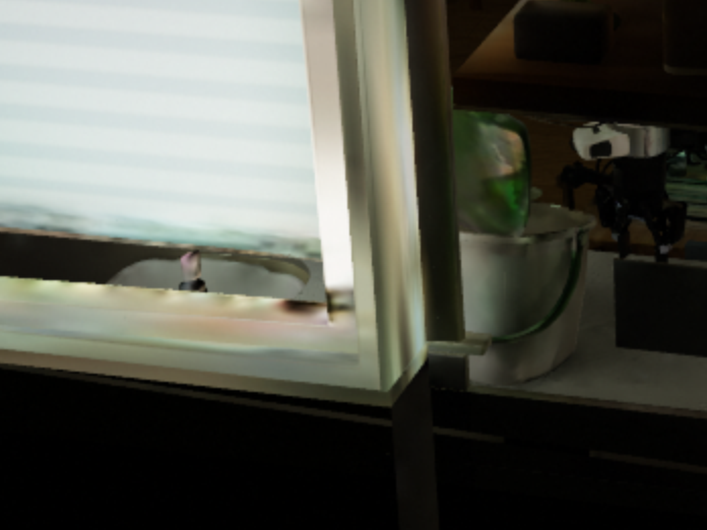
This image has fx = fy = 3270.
Is pixel x=466, y=139 nearer than 7 ft to the camera or not? Reply YES or NO.

NO

How far back from the lens is pixel x=636, y=133, in feet? No need to be exact. Tell me briefly.

It's about 15 ft away.

How far from the camera would you say pixel x=667, y=321 is, in feet? No need to be exact. Tell me briefly.

Its depth is about 13 ft.

In this picture, how far from the camera is pixel x=549, y=496, in feet? No need to be exact. Tell me briefly.

It's about 14 ft away.

If I'm looking through this camera, how far away is pixel x=198, y=394, in feet? No need to be exact. Tell me briefly.

The depth is 14 ft.

How far is pixel x=198, y=394 to pixel x=417, y=516, in feet? No need to be exact. Tell me briefly.

1 ft or so.

Checking: how far is pixel x=417, y=516 from my camera right now, in feet? No need to be exact. Tell me briefly.

About 14 ft from the camera.

What is the distance between the camera and pixel x=376, y=407, in feet? No need to be exact. Tell me briefly.

I'd estimate 14 ft.

